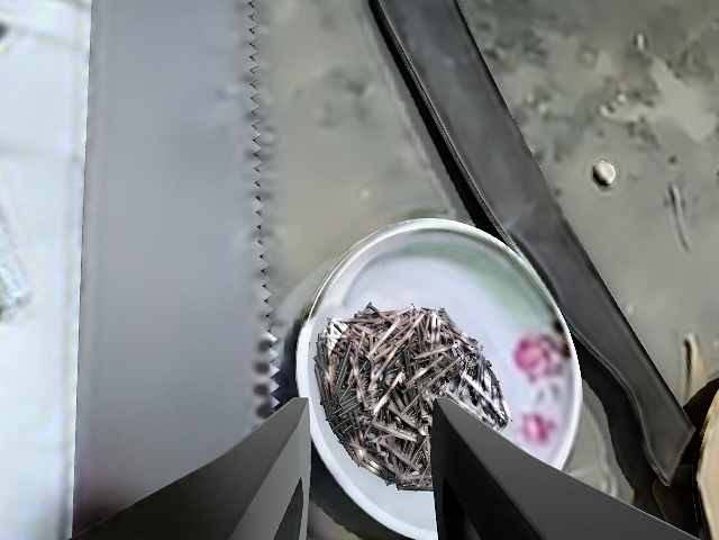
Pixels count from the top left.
1. Distance from camera: which is greater, pixel x=258, y=420 or pixel x=681, y=360?
Pixel x=681, y=360 is the more distant one.
2. Checking: how far is pixel x=422, y=205 from my camera right now (millimetres)?
About 224 millimeters from the camera.
3. please estimate depth for pixel x=281, y=158
I need it in millimetres.
I'd say 206 millimeters.
